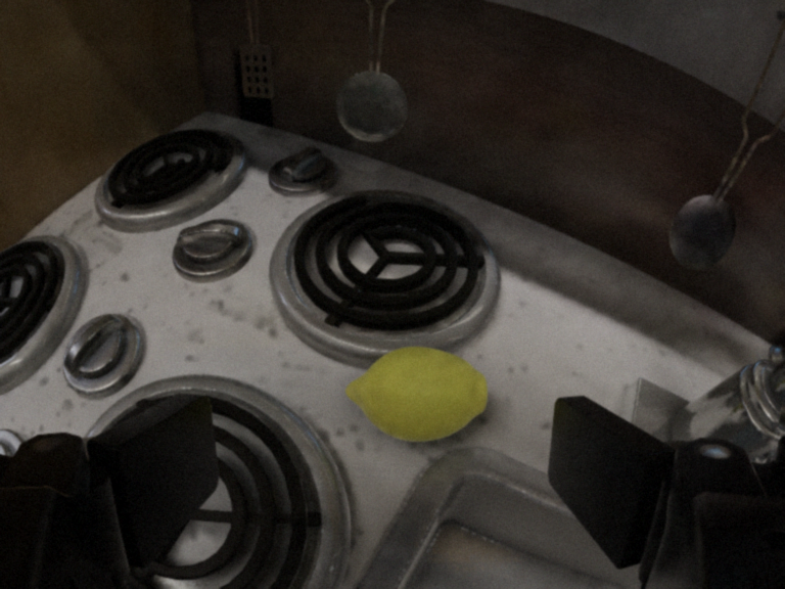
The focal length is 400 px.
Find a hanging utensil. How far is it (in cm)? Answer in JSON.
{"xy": [367, 101], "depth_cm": 21.7}
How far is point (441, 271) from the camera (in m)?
0.230
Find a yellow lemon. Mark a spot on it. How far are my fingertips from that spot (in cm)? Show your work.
Where the fingertips would meet: at (382, 423), depth ≈ 9.5 cm
Yellow lemon: at (394, 404), depth ≈ 14.9 cm
Forward = object depth - fingertip depth = 14.9 - 9.5 = 5.4 cm
Right of the fingertips ≈ 0.3 cm
Down from the fingertips ≈ 1.0 cm
Straight-line distance = √(forward² + right² + down²) = √(5.4² + 0.3² + 1.0²) = 5.5 cm
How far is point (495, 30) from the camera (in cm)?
20.2
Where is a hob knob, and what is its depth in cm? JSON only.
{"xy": [211, 235], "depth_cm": 22.2}
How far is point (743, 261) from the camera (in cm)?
20.4
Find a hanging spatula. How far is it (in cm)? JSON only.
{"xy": [250, 49], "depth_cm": 22.3}
